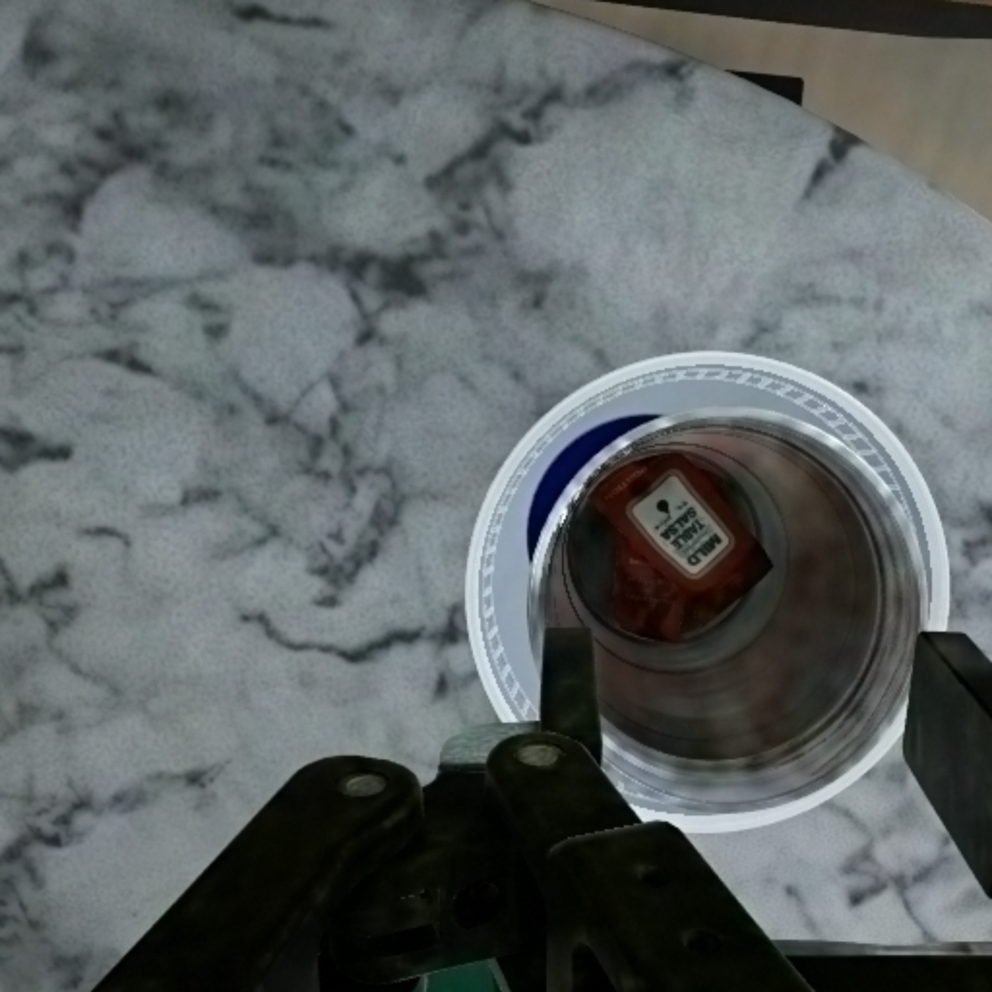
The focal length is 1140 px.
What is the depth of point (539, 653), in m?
0.269
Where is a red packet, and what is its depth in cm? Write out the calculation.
Position in the image: (729, 564)
Opposite edges: (626, 464), (743, 596)
Size in the image = sqrt((743 - 626)^2 + (596 - 464)^2) = 176 px
Physical size: about 5.9 cm
Depth = focal length * physical size / size in the image = 1140 * 5.9 / 176 = 38.2 cm
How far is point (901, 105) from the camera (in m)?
1.114
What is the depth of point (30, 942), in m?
0.418
